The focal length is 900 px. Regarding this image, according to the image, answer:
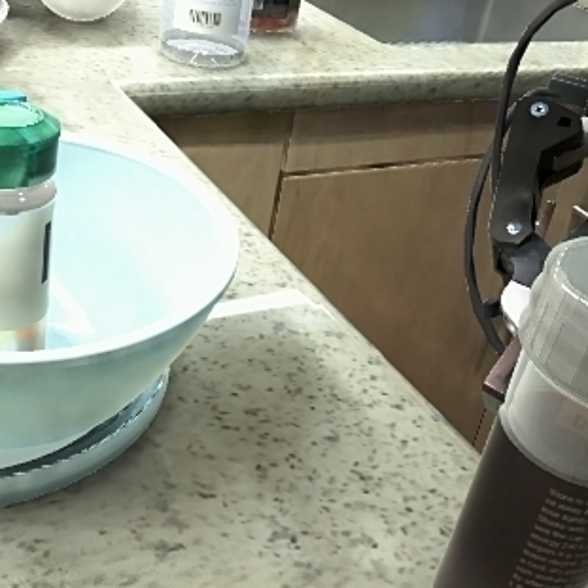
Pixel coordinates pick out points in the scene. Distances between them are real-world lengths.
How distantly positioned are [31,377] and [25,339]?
3.46 inches

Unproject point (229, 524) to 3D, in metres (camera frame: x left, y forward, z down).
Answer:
(0.025, 0.349, 0.086)

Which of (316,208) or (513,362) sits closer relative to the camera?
(513,362)

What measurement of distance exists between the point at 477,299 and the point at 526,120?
0.450 feet

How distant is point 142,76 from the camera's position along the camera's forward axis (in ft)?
2.46

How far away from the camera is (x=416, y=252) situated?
3.465ft

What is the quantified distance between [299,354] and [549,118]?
7.28 inches

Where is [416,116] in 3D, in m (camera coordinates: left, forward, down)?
(-0.128, 0.945, -0.187)

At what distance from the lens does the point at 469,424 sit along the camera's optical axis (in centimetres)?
130.5

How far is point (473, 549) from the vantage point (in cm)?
29.5

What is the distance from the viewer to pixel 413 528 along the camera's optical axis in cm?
36.7

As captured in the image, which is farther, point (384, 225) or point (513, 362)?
point (384, 225)

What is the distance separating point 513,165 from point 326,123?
1.957ft

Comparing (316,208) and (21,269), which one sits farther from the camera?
(316,208)

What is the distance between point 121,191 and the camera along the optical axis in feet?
1.39

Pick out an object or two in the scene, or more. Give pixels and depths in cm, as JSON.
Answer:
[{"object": "spice jar", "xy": [530, 579], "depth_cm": 28.5}]

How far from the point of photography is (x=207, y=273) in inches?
14.94

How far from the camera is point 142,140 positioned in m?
0.64
